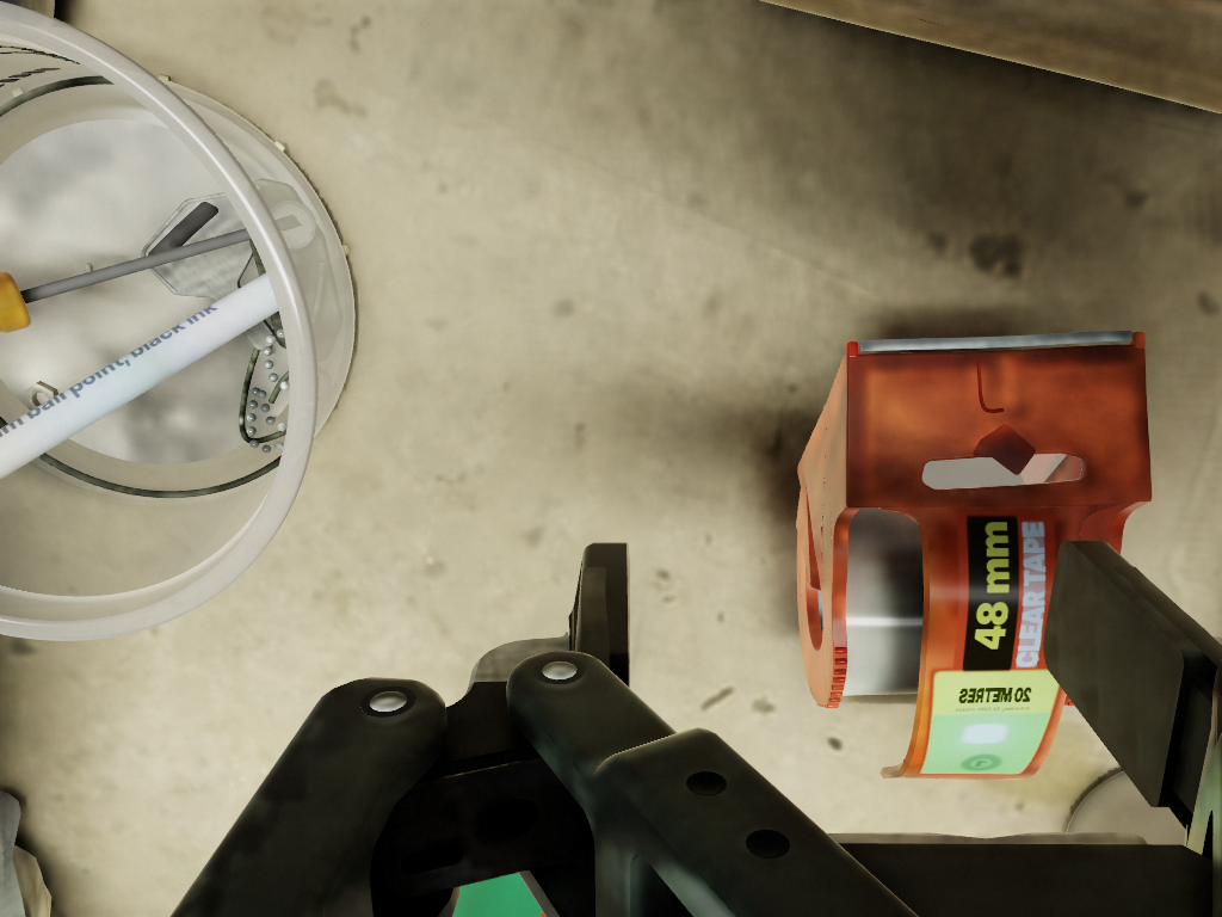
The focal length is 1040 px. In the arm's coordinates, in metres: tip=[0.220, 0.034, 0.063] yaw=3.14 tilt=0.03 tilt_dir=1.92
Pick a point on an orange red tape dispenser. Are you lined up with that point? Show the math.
Orange red tape dispenser: at (892, 540)
Spot straight below the gripper: (754, 407)
Error right in the picture: about 0.026 m
Error up in the picture: about -0.019 m
Picture right, in the arm's axes = (cos(yaw), sin(yaw)) = (cos(3.14), sin(3.14)) = (-1.000, 0.002)
Picture up, in the arm's axes = (-sin(yaw), cos(yaw)) = (-0.002, -1.000)
Move = error right * picture right + error up * picture up = 0.026 * (-1.000, 0.002) + (-0.019) * (-0.002, -1.000) = (-0.026, 0.019) m
New position = tip + move = (0.220, 0.034) + (-0.026, 0.019) = (0.194, 0.053) m
Length of the move = sqrt((-0.026)^2 + 0.019^2) = 0.032 m
Lined up (within 0.02 m)? 0.032 >= 0.02, so no
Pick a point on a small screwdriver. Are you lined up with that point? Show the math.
Small screwdriver: at (8, 303)
Spot straight below the gripper: (754, 407)
Error right in the picture: about -0.151 m
Error up in the picture: about 0.037 m
Picture right, in the arm's axes = (cos(yaw), sin(yaw)) = (cos(3.14), sin(3.14)) = (-1.000, 0.002)
Picture up, in the arm's axes = (-sin(yaw), cos(yaw)) = (-0.002, -1.000)
Move = error right * picture right + error up * picture up = -0.151 * (-1.000, 0.002) + 0.037 * (-0.002, -1.000) = (0.151, -0.037) m
New position = tip + move = (0.220, 0.034) + (0.151, -0.037) = (0.371, -0.003) m
Length of the move = sqrt(0.151^2 + (-0.037)^2) = 0.155 m
Lined up (within 0.02 m)? 0.155 >= 0.02, so no
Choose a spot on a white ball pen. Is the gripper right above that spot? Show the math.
White ball pen: at (48, 429)
Spot straight below the gripper: (754, 407)
Error right in the picture: about -0.148 m
Error up in the picture: about 0.011 m, after correcting for the viewing angle (in raw pixels, the point is below the landing spot)
Picture right, in the arm's axes = (cos(yaw), sin(yaw)) = (cos(3.14), sin(3.14)) = (-1.000, 0.002)
Picture up, in the arm's axes = (-sin(yaw), cos(yaw)) = (-0.002, -1.000)
Move = error right * picture right + error up * picture up = -0.148 * (-1.000, 0.002) + 0.011 * (-0.002, -1.000) = (0.148, -0.011) m
New position = tip + move = (0.220, 0.034) + (0.148, -0.011) = (0.368, 0.023) m
Length of the move = sqrt(0.148^2 + (-0.011)^2) = 0.148 m
Lined up (within 0.02 m)? 0.148 >= 0.02, so no
